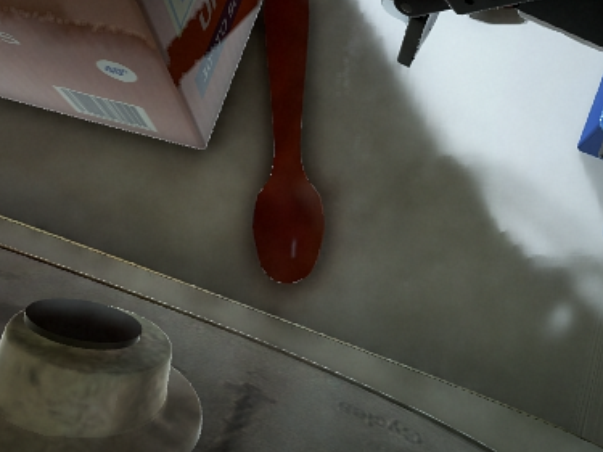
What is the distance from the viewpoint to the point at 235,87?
0.969 feet

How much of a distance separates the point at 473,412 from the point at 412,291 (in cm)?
5.9

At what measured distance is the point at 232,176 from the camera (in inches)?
11.19

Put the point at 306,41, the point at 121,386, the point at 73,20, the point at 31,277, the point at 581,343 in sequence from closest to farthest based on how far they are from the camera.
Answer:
the point at 121,386 → the point at 73,20 → the point at 31,277 → the point at 581,343 → the point at 306,41

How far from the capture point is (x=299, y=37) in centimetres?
29.3

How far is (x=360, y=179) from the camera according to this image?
283mm

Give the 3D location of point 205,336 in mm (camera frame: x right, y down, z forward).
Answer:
(-36, 42, 223)

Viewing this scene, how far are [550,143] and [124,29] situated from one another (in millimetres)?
208

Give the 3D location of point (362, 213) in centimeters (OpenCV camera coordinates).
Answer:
(2.9, -0.6, 27.9)

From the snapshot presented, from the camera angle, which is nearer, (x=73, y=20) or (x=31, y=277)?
(x=73, y=20)

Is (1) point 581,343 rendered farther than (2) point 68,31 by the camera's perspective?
Yes

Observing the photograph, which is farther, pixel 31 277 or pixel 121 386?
pixel 31 277

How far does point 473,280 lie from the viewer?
27.1cm

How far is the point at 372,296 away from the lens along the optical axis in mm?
270

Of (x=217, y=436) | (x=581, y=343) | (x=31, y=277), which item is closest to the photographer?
(x=217, y=436)

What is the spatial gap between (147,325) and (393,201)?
147mm

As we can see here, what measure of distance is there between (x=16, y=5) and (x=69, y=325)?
110mm

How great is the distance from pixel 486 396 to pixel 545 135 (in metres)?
0.131

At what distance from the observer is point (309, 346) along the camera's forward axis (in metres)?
0.249

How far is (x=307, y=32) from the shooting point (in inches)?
11.65

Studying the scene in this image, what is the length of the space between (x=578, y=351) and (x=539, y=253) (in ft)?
0.155

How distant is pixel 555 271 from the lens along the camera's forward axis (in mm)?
272

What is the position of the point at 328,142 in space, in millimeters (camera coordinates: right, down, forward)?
(14, -42, 288)
